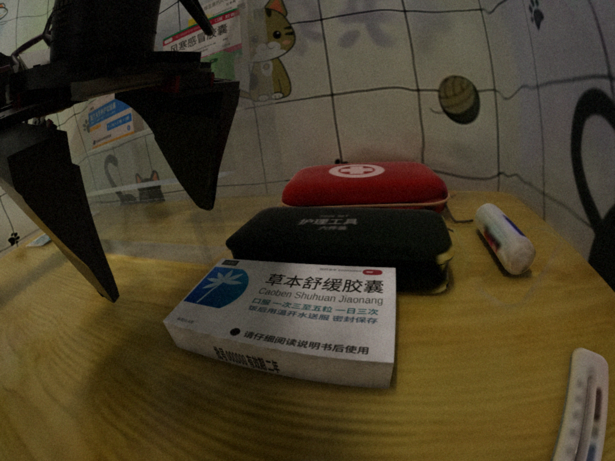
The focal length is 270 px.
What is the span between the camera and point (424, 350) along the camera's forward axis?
128mm

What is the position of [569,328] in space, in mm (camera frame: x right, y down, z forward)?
(169, 63, 106)

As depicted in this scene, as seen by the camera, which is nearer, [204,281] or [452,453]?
[452,453]

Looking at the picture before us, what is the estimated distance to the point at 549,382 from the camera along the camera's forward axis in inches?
3.28

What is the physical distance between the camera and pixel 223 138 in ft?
0.511

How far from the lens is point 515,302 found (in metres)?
0.142

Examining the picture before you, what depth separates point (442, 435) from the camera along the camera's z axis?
0.082m

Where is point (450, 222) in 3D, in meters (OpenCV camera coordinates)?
(0.154, -0.009, 0.262)

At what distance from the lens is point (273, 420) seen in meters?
0.102

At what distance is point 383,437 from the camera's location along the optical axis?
3.47 inches

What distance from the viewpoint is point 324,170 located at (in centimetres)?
32.9

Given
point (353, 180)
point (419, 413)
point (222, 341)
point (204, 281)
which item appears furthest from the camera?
point (353, 180)

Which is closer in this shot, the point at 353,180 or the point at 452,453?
the point at 452,453

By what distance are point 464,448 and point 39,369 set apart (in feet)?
0.898

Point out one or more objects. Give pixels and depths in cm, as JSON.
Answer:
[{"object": "white thermometer", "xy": [577, 370], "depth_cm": 7.8}, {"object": "white small bottle", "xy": [515, 257], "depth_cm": 15.7}]

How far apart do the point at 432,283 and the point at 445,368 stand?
0.065 metres

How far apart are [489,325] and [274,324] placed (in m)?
0.128

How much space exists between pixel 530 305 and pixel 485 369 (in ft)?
0.228
